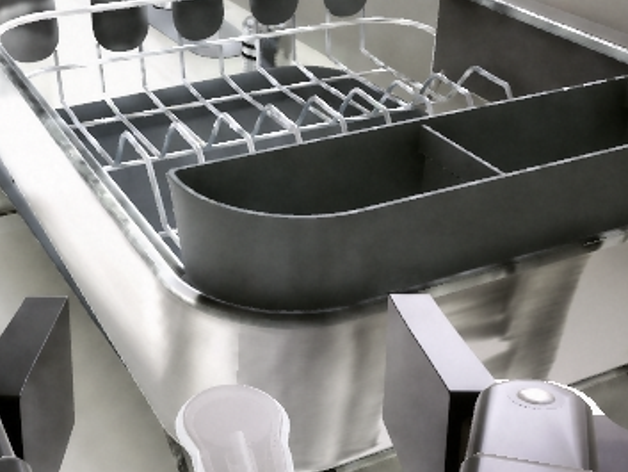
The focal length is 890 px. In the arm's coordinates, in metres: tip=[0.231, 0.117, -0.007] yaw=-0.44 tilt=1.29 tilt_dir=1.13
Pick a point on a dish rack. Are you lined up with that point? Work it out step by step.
Dish rack: at (200, 184)
Where the gripper would land if it went straight down: (227, 414)
Gap right in the image ≈ -0.005 m
Gap up in the image ≈ 0.148 m
Image right, in the arm's axes = (cos(yaw), sin(yaw)) = (cos(-0.44), sin(-0.44)) = (0.905, -0.426)
Image up, in the arm's axes = (-sin(yaw), cos(yaw)) = (0.426, 0.905)
Move = gap right × image right + gap up × image up = -0.005 × (0.905, -0.426) + 0.148 × (0.426, 0.905) = (0.059, 0.136) m
Target = tip + move = (0.231, 0.117) + (0.059, 0.136) = (0.290, 0.253) m
Distance to move = √(0.059² + 0.136²) = 0.148 m
Lined up (within 0.02 m)? 0.148 ≥ 0.02, so no
